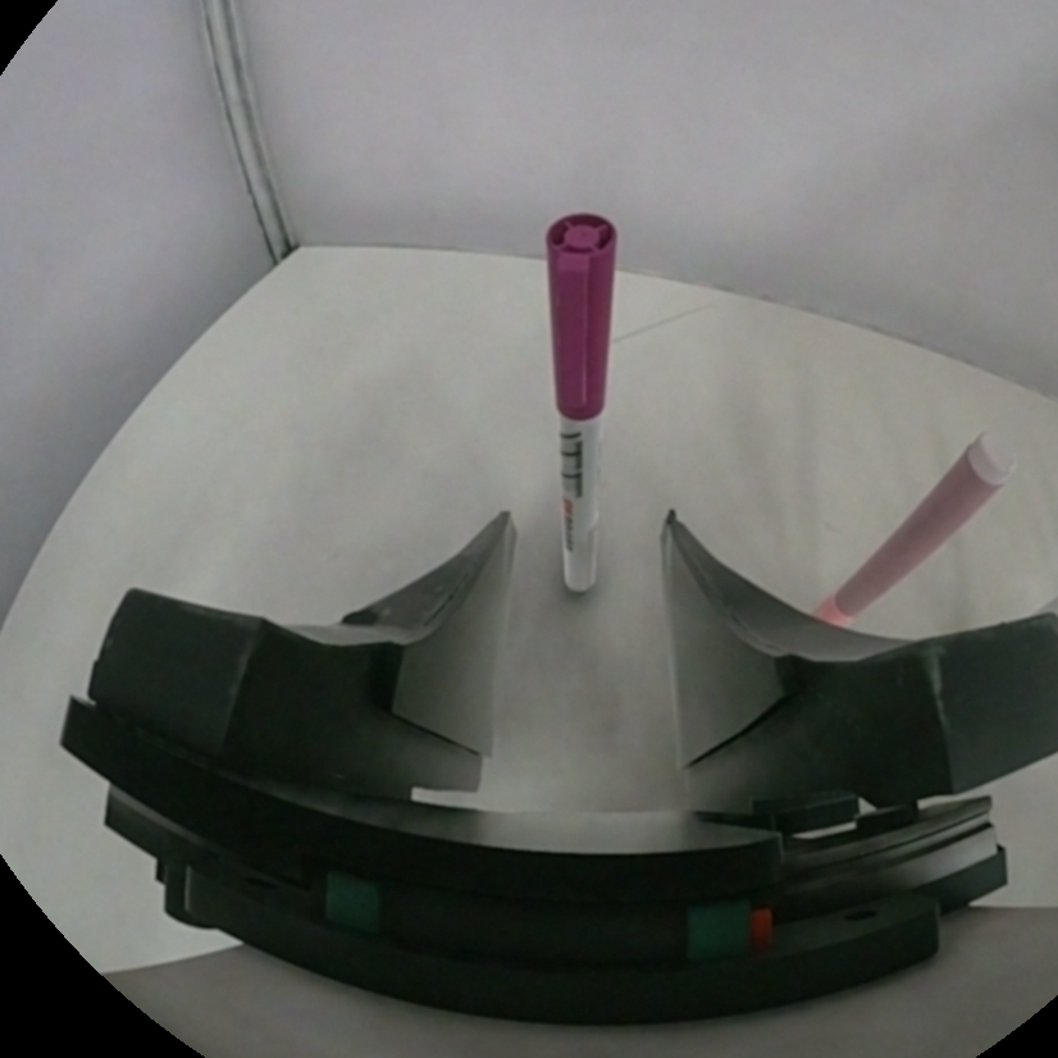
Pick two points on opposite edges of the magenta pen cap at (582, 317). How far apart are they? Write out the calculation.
Real size ≈ 1.1 cm
Edges: (549, 317), (612, 317)
Size in the image = 612 − 549 = 63 px
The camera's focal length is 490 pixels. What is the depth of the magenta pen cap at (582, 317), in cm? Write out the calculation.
Depth = focal length × real size ÷ size in the image = 490 × 1.1 ÷ 63 = 8.6 cm
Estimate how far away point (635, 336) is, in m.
0.281
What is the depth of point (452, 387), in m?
0.252
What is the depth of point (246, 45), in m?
0.235
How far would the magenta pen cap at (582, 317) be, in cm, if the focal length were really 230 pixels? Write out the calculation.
Depth = focal length × real size ÷ size in the image = 230 × 1.1 ÷ 63 = 4.0 cm
